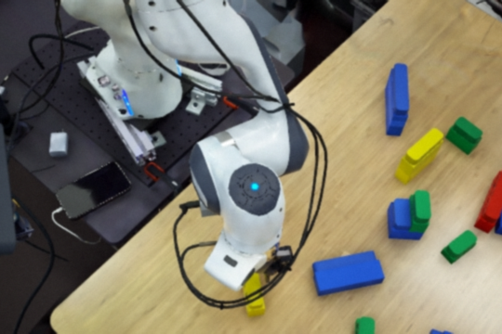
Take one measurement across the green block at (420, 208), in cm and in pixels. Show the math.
Physical size ~ 8.5 cm
Opposite edges: (420, 190), (420, 232)
Size in the image = 232 - 190 = 42 px
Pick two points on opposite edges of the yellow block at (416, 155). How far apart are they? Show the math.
Physical size ~ 11.0 cm
Opposite edges: (401, 170), (442, 133)
Size in the image = sqrt((442 - 401)**2 + (170 - 133)**2) = 55 px
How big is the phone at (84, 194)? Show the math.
Physical size ~ 14.6 cm
Opposite edges: (62, 207), (124, 173)
Size in the image = sqrt((124 - 62)**2 + (207 - 173)**2) = 71 px
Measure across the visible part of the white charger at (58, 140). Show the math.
Physical size ~ 5.3 cm
Opposite edges: (58, 132), (58, 156)
Size in the image = 156 - 132 = 24 px
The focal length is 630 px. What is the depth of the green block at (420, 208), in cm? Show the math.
Depth = focal length * physical size / size in the image = 630 * 8.5 / 42 = 127.5 cm
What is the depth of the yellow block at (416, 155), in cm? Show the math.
Depth = focal length * physical size / size in the image = 630 * 11.0 / 55 = 126.0 cm
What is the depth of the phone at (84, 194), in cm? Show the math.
Depth = focal length * physical size / size in the image = 630 * 14.6 / 71 = 129.5 cm
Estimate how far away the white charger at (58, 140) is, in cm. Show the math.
Depth = focal length * physical size / size in the image = 630 * 5.3 / 24 = 139.1 cm
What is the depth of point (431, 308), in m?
1.200
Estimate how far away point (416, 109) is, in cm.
142.7
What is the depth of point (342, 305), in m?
1.197
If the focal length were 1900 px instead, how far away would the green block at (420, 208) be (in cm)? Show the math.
Depth = focal length * physical size / size in the image = 1900 * 8.5 / 42 = 384.5 cm
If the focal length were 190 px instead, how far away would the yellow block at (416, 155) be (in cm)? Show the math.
Depth = focal length * physical size / size in the image = 190 * 11.0 / 55 = 38.0 cm
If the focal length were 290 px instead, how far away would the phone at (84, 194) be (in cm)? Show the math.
Depth = focal length * physical size / size in the image = 290 * 14.6 / 71 = 59.6 cm
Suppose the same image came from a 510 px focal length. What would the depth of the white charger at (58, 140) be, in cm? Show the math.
Depth = focal length * physical size / size in the image = 510 * 5.3 / 24 = 112.6 cm
